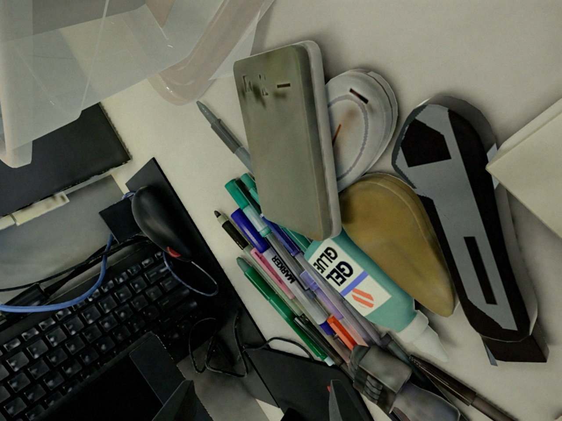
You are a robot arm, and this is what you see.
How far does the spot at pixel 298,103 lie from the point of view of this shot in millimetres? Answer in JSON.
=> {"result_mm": 176}
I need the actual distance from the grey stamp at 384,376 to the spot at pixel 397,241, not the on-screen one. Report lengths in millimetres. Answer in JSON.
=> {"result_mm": 108}
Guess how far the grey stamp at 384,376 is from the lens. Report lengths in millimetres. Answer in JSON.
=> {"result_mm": 246}
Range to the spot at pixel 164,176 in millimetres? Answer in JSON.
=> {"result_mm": 379}
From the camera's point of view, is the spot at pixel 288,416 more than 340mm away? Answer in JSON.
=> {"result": true}
